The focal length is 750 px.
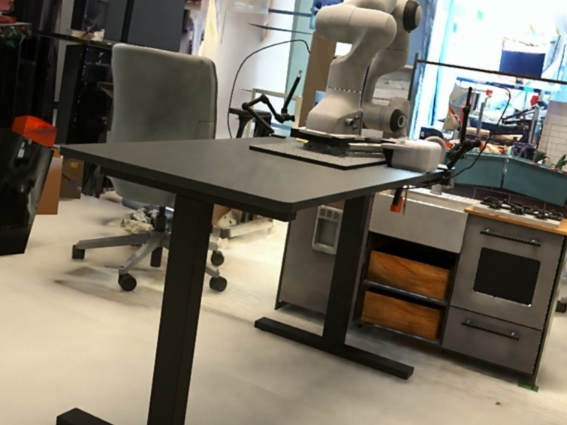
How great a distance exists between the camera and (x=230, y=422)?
2.075 meters

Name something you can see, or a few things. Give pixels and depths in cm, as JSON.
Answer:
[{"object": "white rounded equipment", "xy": [423, 162], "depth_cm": 217.5}, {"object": "teal planter box", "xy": [517, 172], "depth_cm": 279.2}, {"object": "oven door", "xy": [501, 265], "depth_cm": 264.3}, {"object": "oven drawer", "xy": [473, 339], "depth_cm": 271.2}]

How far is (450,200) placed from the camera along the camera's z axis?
9.307 ft

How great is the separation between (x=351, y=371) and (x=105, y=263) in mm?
1313

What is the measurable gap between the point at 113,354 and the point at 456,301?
1225mm

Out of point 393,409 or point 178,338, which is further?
point 393,409

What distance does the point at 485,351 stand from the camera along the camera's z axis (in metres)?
2.698

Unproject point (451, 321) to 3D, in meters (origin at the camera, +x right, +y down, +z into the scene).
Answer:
(0.619, 0.399, 2.738)

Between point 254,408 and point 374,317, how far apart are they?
833 mm

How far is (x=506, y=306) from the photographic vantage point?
2.644 meters

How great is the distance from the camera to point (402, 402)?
7.785 feet

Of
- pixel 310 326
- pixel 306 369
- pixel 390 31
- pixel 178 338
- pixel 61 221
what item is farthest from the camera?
pixel 61 221

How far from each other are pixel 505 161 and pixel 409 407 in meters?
1.047

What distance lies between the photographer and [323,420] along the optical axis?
216.6cm

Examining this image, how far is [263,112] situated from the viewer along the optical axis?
318.7cm

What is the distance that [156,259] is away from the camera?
10.758 ft

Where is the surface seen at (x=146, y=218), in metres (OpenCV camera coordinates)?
(-0.774, 0.036, 4.231)

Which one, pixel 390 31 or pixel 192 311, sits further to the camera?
pixel 390 31
